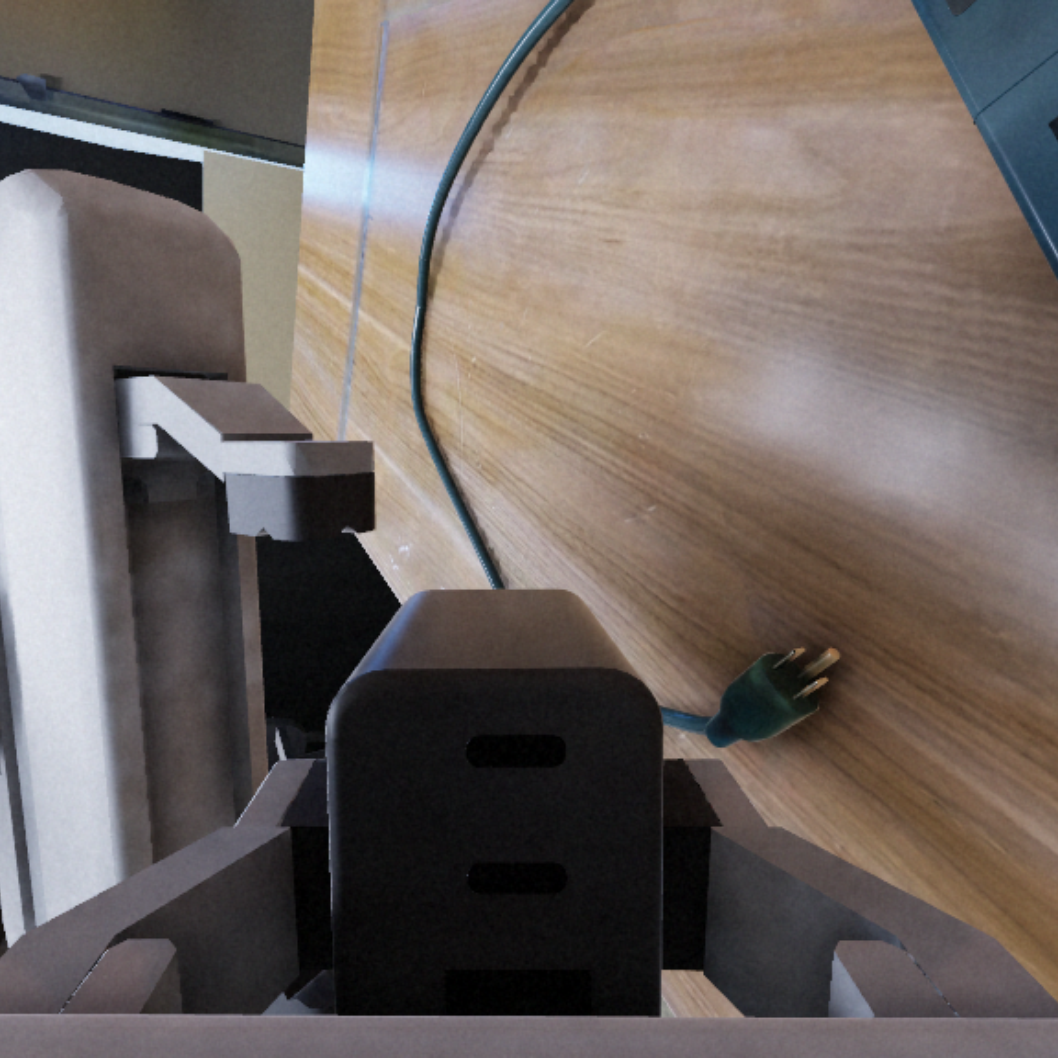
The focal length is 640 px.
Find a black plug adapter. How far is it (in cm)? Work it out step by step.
Location: (511, 897)
Opposite edges: (328, 802), (662, 802)
Span in pixels = 662 − 328 = 334 px
Real span ≈ 2.9 cm
Depth = focal length × real span / span in pixels = 640 × 2.9 / 334 = 5.6 cm
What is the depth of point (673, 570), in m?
0.305
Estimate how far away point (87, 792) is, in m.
0.124
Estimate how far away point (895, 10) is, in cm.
20.7
